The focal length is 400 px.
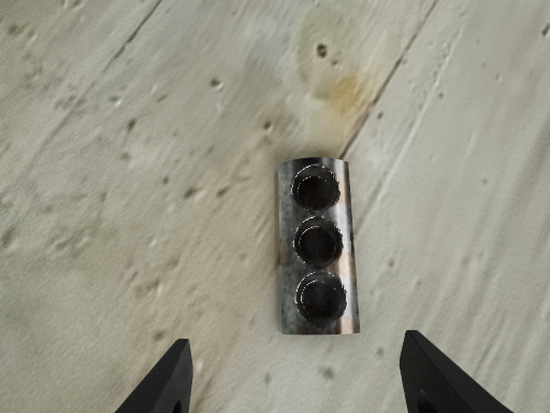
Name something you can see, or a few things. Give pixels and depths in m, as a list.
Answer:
- metal block [320,273]: 0.165 m

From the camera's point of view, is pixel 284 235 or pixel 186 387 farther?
pixel 284 235

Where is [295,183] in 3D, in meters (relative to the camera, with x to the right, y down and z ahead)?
(0.009, -0.010, 0.178)

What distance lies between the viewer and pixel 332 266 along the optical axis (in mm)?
165

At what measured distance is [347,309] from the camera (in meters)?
0.163

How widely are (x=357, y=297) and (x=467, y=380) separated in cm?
8.4

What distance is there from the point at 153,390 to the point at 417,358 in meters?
0.063

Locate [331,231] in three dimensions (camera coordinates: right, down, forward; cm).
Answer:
(2.4, 1.1, 17.5)

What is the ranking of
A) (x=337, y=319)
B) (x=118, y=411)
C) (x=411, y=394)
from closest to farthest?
(x=118, y=411) → (x=411, y=394) → (x=337, y=319)

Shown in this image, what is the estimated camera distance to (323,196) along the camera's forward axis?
0.180m

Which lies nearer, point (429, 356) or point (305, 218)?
point (429, 356)

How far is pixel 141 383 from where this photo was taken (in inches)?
3.50

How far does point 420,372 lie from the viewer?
0.323 ft

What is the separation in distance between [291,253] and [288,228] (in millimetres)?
11

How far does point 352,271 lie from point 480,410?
9.5 cm

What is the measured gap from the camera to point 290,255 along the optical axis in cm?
17.0

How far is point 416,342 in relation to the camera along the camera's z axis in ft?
0.334

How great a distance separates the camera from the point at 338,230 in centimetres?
17.1
